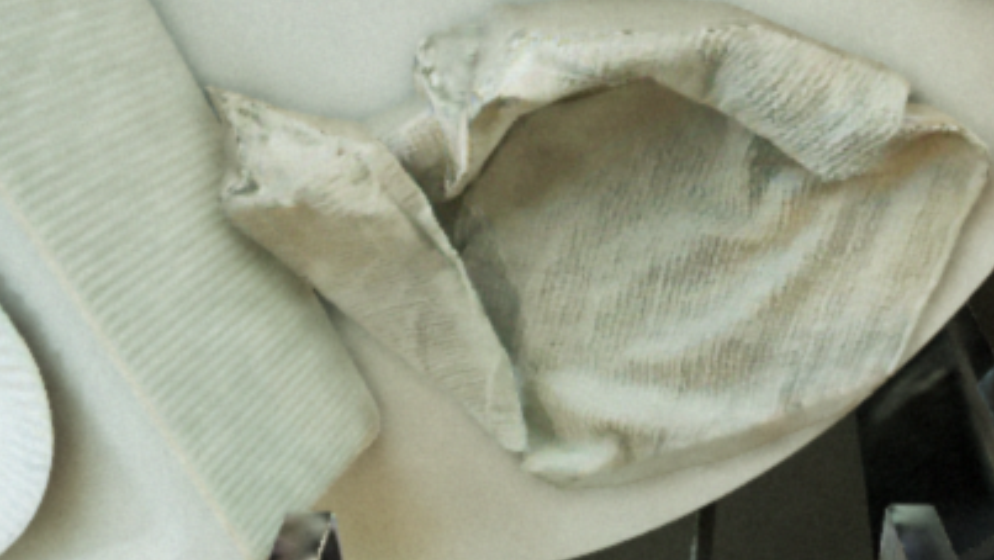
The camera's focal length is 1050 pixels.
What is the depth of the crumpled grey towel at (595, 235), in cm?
55.7
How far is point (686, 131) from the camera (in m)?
0.530
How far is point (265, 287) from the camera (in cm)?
57.6
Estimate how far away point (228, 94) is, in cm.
55.2
